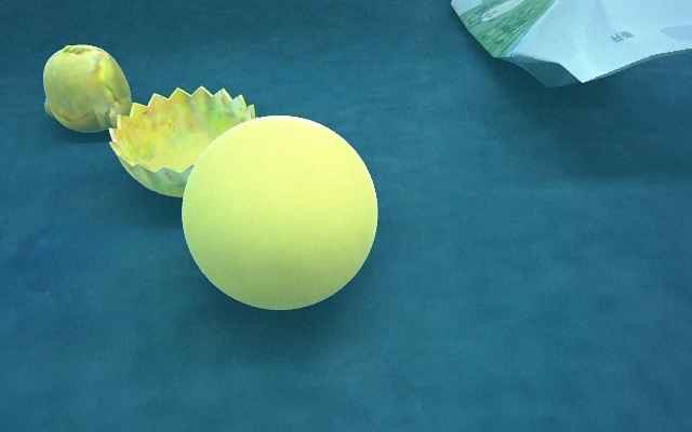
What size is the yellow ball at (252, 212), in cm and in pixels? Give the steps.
Real size ≈ 4.7 cm
Edges: (181, 212), (377, 212)
Size in pixels = 377 - 181 = 196 px
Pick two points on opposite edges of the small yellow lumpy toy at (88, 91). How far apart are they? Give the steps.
Real size ≈ 3.3 cm
Edges: (88, 45), (88, 132)
Size in pixels = 132 - 45 = 87 px
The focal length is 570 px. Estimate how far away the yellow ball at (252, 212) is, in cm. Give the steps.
Distance from the camera = focal length × real size / size in pixels = 570 × 4.7 / 196 = 13.7 cm
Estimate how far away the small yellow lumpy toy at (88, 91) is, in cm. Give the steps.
Distance from the camera = focal length × real size / size in pixels = 570 × 3.3 / 87 = 21.6 cm
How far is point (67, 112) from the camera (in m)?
0.213
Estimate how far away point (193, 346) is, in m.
0.151
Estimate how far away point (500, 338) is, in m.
0.152
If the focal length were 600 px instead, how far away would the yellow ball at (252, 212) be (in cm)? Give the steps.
Distance from the camera = focal length × real size / size in pixels = 600 × 4.7 / 196 = 14.4 cm
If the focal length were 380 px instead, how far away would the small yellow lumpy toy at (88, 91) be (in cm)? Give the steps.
Distance from the camera = focal length × real size / size in pixels = 380 × 3.3 / 87 = 14.4 cm
